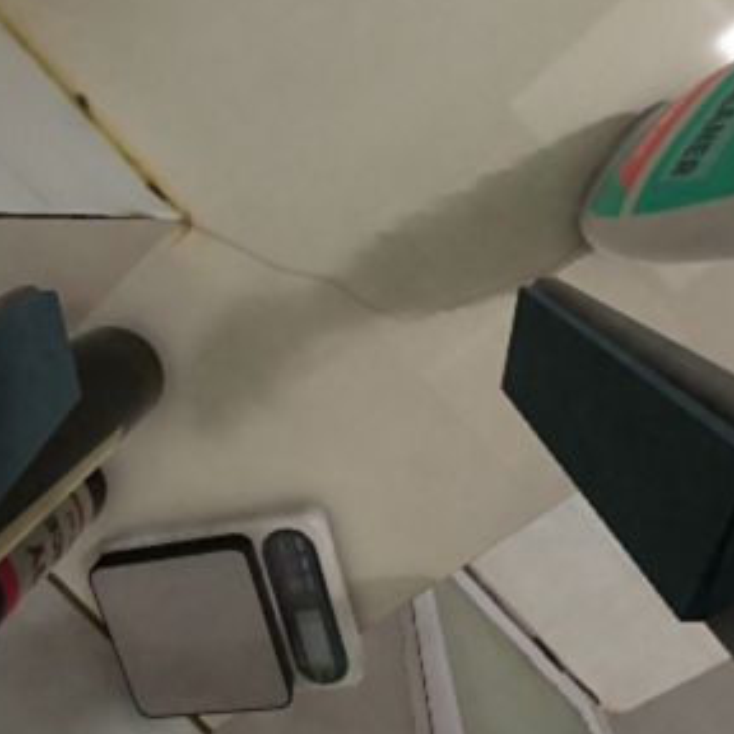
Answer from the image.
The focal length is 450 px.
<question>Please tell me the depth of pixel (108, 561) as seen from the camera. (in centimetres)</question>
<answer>30 centimetres or so.</answer>
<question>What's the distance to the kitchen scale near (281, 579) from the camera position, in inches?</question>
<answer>That's 13 inches.</answer>
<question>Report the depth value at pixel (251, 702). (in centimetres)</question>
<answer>Roughly 33 centimetres from the viewpoint.</answer>
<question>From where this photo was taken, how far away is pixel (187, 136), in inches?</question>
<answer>9 inches from the camera.</answer>
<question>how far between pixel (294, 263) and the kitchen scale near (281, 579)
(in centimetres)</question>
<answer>That's roughly 21 centimetres.</answer>
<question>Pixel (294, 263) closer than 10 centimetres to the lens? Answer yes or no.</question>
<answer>No.</answer>
